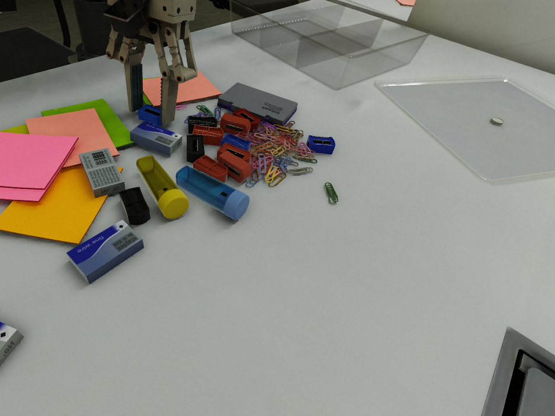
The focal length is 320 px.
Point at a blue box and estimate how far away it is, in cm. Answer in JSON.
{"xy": [101, 254], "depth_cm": 25.3}
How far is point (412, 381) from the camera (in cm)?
22.2
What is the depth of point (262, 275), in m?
0.268
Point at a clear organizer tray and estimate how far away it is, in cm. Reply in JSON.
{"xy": [335, 45], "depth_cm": 57.4}
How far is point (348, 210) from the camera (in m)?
0.331
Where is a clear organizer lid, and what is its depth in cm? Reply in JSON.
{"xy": [551, 140], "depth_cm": 46.2}
